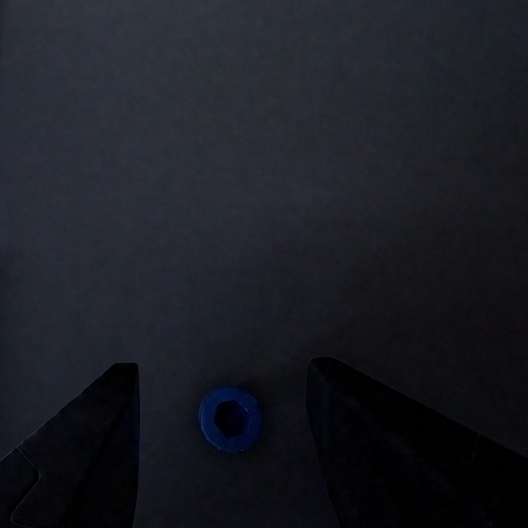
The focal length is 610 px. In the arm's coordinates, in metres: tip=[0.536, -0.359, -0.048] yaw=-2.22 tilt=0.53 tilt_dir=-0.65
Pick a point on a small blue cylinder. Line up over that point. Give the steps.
Small blue cylinder: at (223, 421)
Where the gripper would land: (216, 388)
Gap right in the image ≈ 0.001 m
Gap up in the image ≈ -0.007 m
Image right, in the arm's axes = (cos(yaw), sin(yaw)) = (cos(-2.22), sin(-2.22)) = (-0.605, -0.797)
Image up, in the arm's axes = (-sin(yaw), cos(yaw)) = (0.797, -0.605)
Move = gap right × image right + gap up × image up = 0.001 × (-0.605, -0.797) + (-0.007) × (0.797, -0.605) = (-0.006, 0.003) m
Target = tip + move = (0.536, -0.359) + (-0.006, 0.003) = (0.530, -0.356) m
Distance to move = √((-0.006)² + 0.003²) = 0.007 m
Lined up to begin with (within 0.02 m)? 0.007 < 0.02, so yes
